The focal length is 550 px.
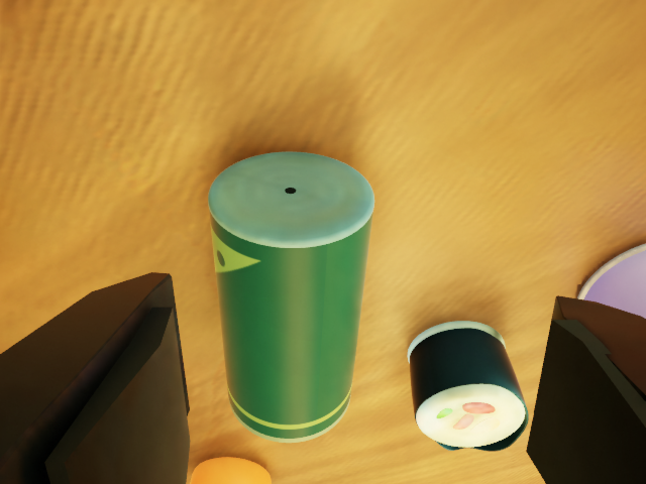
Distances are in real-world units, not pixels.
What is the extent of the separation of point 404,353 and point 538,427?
121 millimetres

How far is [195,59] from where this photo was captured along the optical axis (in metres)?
0.133

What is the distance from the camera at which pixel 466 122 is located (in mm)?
142

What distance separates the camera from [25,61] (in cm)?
13.4

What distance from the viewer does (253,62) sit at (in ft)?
0.437

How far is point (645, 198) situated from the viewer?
0.156 metres

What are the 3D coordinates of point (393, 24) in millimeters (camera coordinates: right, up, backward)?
(16, 51, -127)

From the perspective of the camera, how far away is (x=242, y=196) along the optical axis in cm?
12.9

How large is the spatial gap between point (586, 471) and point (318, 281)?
70 millimetres

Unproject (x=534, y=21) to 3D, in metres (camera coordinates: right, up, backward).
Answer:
(0.049, 0.051, -0.126)

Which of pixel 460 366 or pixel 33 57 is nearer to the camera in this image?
pixel 33 57

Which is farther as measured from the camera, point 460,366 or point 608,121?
point 460,366

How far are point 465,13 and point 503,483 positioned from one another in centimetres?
21.6

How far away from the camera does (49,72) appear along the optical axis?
0.444ft

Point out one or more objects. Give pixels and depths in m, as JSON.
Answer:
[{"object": "green can", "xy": [314, 215], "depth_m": 0.124}]

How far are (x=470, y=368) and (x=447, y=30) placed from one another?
0.100 m

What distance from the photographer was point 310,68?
0.439 ft

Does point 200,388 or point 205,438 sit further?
point 205,438
